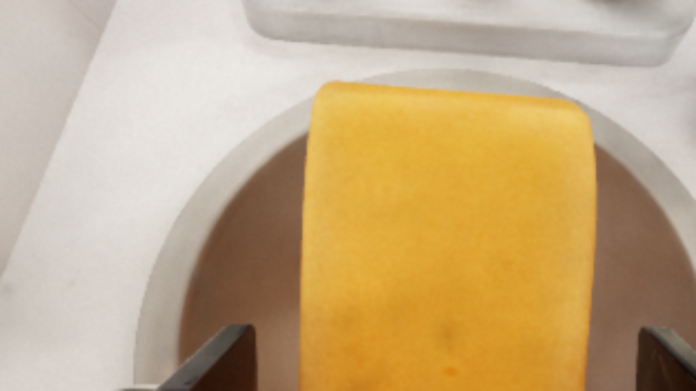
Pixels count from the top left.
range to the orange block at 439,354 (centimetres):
11.3
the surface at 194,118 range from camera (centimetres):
20.2
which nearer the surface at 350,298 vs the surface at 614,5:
surface at 350,298
